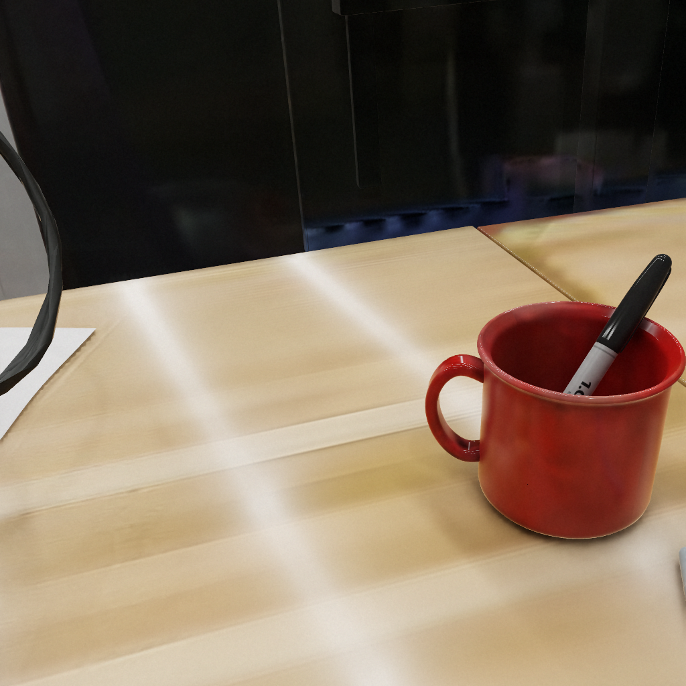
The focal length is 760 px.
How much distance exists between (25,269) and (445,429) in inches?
51.40

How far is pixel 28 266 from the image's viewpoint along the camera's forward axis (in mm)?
1470

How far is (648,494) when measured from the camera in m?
0.345

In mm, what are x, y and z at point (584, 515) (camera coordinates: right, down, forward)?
(106, 76, 331)

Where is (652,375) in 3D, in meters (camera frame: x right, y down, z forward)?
(0.143, 0.015, 0.349)

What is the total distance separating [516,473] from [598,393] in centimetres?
7.9

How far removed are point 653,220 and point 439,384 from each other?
0.429m

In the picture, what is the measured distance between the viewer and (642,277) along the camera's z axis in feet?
1.138

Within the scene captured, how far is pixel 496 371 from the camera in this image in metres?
0.320

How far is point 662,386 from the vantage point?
0.995ft

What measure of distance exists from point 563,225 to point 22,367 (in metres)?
0.518

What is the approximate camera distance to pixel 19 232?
1.436 meters

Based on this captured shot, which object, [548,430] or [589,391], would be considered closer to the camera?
[548,430]

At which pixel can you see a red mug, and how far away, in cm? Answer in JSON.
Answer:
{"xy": [587, 469], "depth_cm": 31.9}

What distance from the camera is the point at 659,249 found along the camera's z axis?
2.062ft

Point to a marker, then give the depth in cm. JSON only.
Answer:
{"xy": [598, 364], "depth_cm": 34.7}

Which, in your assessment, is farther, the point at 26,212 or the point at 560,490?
the point at 26,212

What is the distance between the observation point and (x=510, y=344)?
0.370 meters

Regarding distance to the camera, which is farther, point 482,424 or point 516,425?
point 482,424
